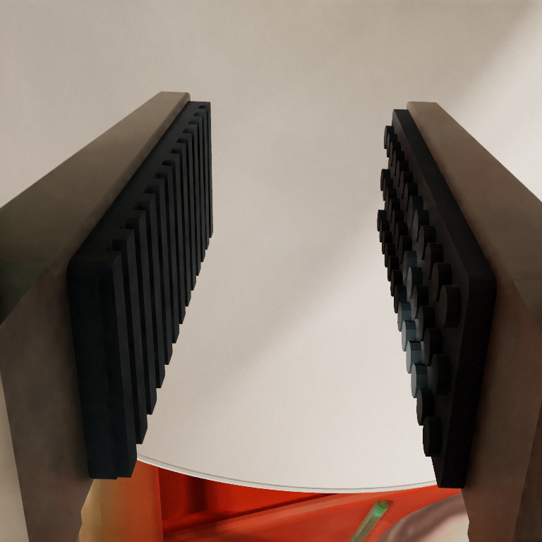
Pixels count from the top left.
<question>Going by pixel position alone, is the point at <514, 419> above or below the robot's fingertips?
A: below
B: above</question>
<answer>A</answer>
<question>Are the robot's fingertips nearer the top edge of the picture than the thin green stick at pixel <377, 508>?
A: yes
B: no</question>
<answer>A</answer>
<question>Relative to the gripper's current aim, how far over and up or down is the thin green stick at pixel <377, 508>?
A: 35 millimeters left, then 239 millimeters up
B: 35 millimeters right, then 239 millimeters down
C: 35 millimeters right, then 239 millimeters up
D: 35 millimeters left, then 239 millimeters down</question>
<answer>B</answer>
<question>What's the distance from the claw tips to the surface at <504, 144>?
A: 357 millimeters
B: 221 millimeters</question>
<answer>B</answer>
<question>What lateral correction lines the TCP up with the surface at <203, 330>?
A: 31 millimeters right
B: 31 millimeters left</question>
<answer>B</answer>
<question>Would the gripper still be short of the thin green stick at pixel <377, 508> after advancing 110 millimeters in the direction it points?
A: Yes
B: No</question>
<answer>A</answer>
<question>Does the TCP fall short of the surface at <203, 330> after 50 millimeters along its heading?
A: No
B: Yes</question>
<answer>B</answer>
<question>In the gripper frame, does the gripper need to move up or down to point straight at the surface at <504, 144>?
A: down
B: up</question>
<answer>A</answer>
